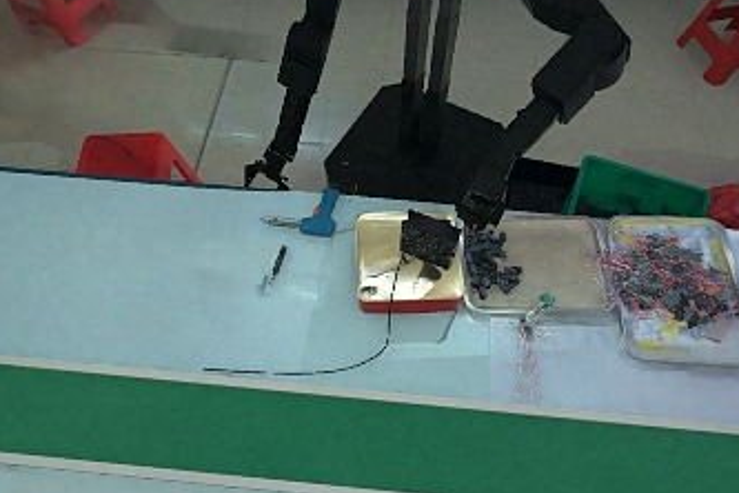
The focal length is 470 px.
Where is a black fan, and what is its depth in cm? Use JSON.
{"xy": [418, 232], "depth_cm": 97.0}
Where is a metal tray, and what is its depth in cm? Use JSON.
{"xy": [713, 245], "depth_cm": 114.5}
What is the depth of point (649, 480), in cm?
93.0
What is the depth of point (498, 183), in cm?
94.7
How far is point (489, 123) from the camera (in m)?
1.995
